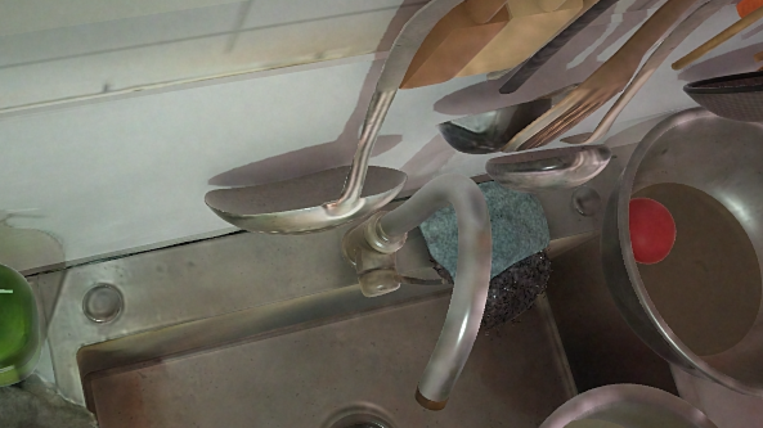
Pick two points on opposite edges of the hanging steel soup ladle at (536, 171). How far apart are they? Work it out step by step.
Real span ~ 8.3 cm
Opposite edges: (491, 178), (608, 161)
Span in pixels = sqrt((608 - 491)**2 + (178 - 161)**2) = 118 px
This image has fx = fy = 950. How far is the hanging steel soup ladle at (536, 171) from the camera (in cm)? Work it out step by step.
Depth = focal length * real span / span in pixels = 950 * 8.3 / 118 = 66.8 cm
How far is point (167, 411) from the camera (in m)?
1.07
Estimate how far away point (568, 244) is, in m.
1.10
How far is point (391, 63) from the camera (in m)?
0.54
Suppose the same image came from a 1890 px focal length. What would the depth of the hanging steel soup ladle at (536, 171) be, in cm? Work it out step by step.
Depth = focal length * real span / span in pixels = 1890 * 8.3 / 118 = 132.9 cm
